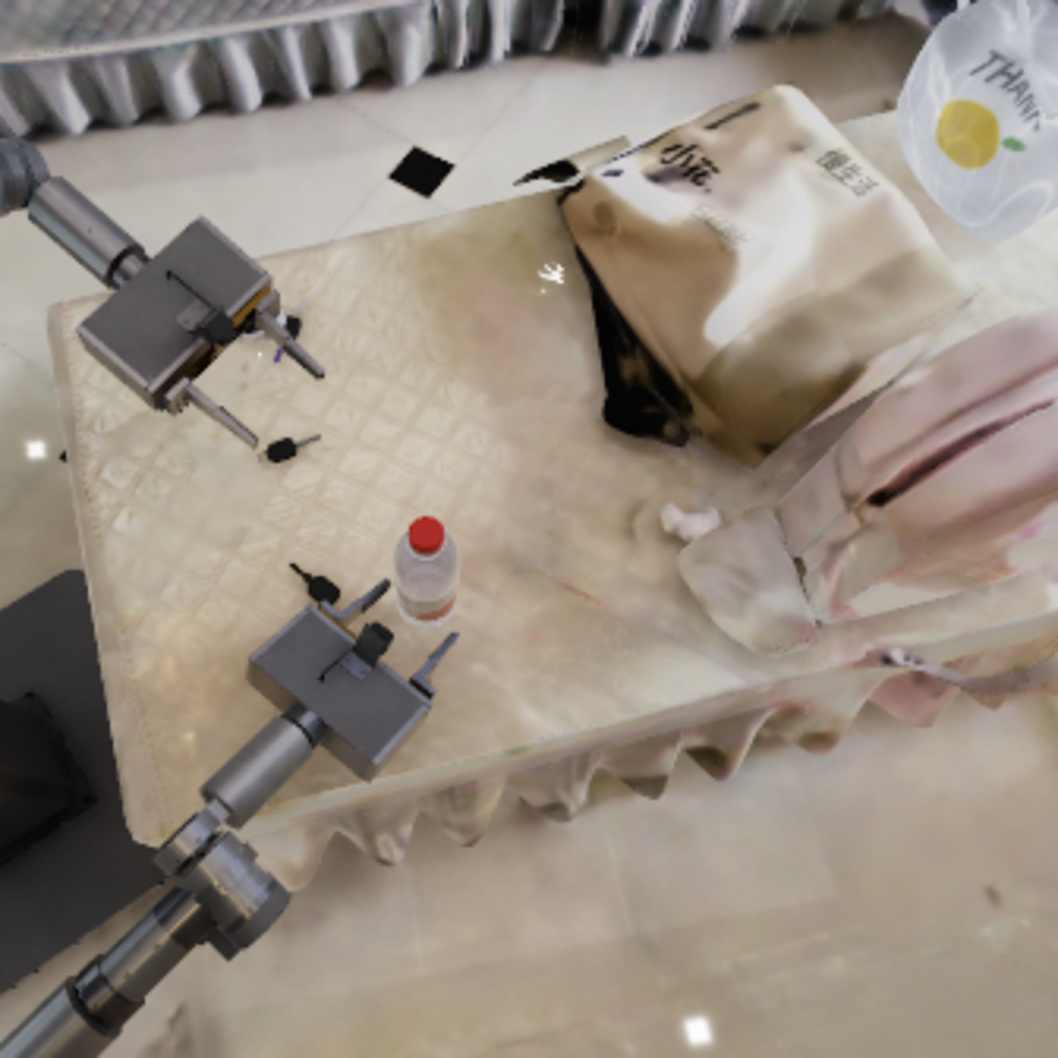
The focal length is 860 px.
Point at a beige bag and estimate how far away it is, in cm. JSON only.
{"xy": [839, 297], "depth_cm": 87.0}
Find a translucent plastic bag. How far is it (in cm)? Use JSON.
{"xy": [984, 118], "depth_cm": 97.6}
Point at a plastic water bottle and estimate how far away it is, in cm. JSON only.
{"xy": [436, 580], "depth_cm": 74.9}
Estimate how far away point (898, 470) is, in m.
0.77
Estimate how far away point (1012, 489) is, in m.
0.68
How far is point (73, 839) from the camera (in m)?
1.19
